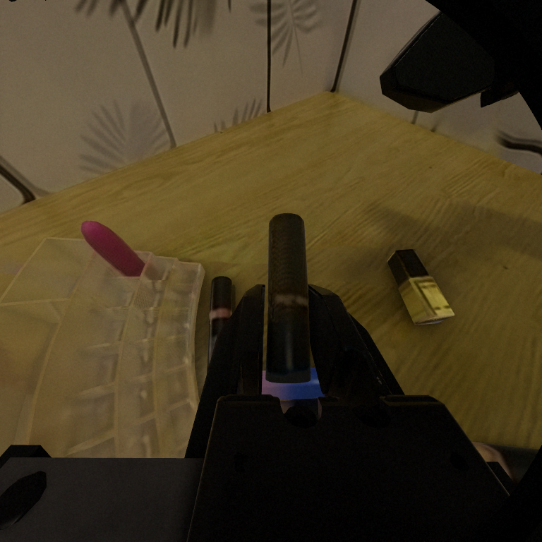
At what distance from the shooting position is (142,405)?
0.457 ft

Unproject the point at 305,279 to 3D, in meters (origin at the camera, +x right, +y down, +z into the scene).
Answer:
(0.017, 0.004, 0.097)

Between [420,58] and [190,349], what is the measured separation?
0.193m

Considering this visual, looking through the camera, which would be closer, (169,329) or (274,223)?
(274,223)

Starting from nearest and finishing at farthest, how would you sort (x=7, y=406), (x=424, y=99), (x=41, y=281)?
1. (x=424, y=99)
2. (x=7, y=406)
3. (x=41, y=281)

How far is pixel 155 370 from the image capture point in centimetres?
13.6

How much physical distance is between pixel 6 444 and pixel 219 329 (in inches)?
5.63

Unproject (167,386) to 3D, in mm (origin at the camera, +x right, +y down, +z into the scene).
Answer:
(-75, 84, 145)

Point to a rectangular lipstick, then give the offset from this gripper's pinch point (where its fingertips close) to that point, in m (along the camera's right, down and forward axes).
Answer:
(412, 262), offset (0.123, -0.018, 0.074)

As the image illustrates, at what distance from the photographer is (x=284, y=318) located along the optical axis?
0.088 metres

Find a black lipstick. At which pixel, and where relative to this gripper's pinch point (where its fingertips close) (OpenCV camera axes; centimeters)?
[296,341], offset (0.2, 2.1, -2.6)

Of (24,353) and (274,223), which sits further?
(24,353)

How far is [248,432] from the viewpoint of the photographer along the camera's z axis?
2.6 cm

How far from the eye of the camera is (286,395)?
0.432 ft

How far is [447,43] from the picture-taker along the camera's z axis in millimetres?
70

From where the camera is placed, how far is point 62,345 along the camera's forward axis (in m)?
0.126

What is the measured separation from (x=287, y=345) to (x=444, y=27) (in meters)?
0.127

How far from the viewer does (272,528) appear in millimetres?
19

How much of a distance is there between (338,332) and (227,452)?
0.153 feet
